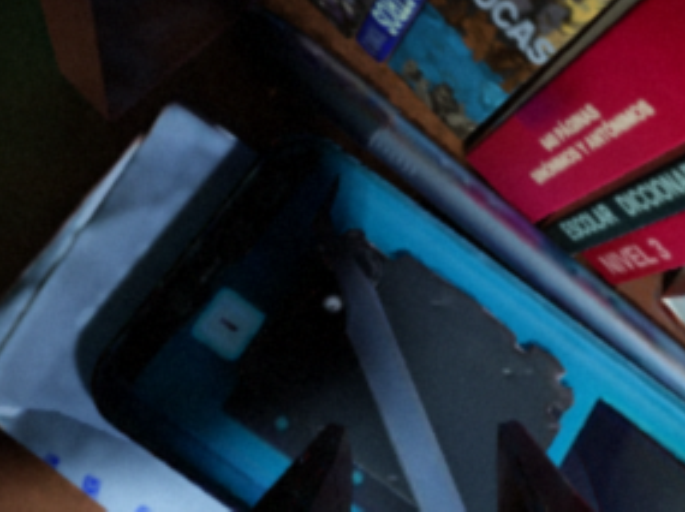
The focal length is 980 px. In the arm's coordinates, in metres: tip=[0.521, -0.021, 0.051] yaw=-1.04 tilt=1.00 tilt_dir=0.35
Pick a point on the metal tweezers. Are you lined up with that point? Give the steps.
Metal tweezers: pixel (400, 426)
Where the gripper would land if lowered vertically: (332, 415)
Gap right in the picture ~ 0.014 m
Gap up in the picture ~ -0.002 m
Picture right, in the arm's axes = (cos(yaw), sin(yaw)) = (cos(-1.04), sin(-1.04)) = (0.506, -0.862)
Picture up, in the arm's axes = (-sin(yaw), cos(yaw)) = (0.862, 0.506)
Move = gap right * picture right + gap up * picture up = 0.014 * (0.506, -0.862) + (-0.002) * (0.862, 0.506) = (0.005, -0.013) m
Goal = tip + move = (0.521, -0.021) + (0.005, -0.013) = (0.526, -0.034) m
Length of the move = sqrt(0.005**2 + (-0.013)**2) = 0.014 m
Lined up (within 0.02 m)? 0.014 < 0.02, so yes
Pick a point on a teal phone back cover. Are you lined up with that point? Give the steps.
Teal phone back cover: pixel (231, 258)
Where the gripper would land if lowered vertically: (332, 415)
Gap right in the picture ~ -0.023 m
Gap up in the picture ~ 0.033 m
Picture right, in the arm's axes = (cos(yaw), sin(yaw)) = (cos(-1.04), sin(-1.04)) = (0.506, -0.862)
Picture up, in the arm's axes = (-sin(yaw), cos(yaw)) = (0.862, 0.506)
Move = gap right * picture right + gap up * picture up = -0.023 * (0.506, -0.862) + 0.033 * (0.862, 0.506) = (0.017, 0.037) m
Goal = tip + move = (0.521, -0.021) + (0.017, 0.037) = (0.538, 0.016) m
Length of the move = sqrt(0.017**2 + 0.037**2) = 0.041 m
Lined up (within 0.02 m)? 0.041 >= 0.02, so no
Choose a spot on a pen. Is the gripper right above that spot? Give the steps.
Pen: pixel (558, 272)
Where the gripper would land if lowered vertically: (332, 415)
Gap right in the picture ~ 0.052 m
Gap up in the picture ~ 0.032 m
Picture right, in the arm's axes = (cos(yaw), sin(yaw)) = (cos(-1.04), sin(-1.04)) = (0.506, -0.862)
Picture up, in the arm's axes = (-sin(yaw), cos(yaw)) = (0.862, 0.506)
Move = gap right * picture right + gap up * picture up = 0.052 * (0.506, -0.862) + 0.032 * (0.862, 0.506) = (0.054, -0.029) m
Goal = tip + move = (0.521, -0.021) + (0.054, -0.029) = (0.575, -0.050) m
Length of the move = sqrt(0.054**2 + (-0.029)**2) = 0.061 m
Lined up (within 0.02 m)? 0.061 >= 0.02, so no
